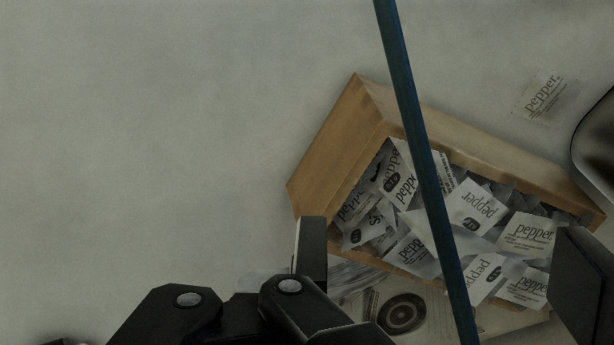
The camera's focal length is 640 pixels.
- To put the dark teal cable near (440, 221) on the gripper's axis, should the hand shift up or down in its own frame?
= down
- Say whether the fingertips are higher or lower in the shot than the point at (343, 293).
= higher
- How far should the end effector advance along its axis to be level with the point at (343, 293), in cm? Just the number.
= 27.1
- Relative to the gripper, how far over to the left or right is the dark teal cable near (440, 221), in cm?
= 2.1 to the right
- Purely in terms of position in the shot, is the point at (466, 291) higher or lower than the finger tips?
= lower
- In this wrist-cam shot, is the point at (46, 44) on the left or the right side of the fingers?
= left
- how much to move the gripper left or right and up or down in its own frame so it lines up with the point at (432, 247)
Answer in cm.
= 3.6 to the right, then 8.1 down
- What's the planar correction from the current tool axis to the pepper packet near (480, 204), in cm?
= 6.2 to the right, then 5.5 down
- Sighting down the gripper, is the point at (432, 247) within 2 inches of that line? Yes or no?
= no
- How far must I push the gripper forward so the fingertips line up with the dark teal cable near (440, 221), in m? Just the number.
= 0.088
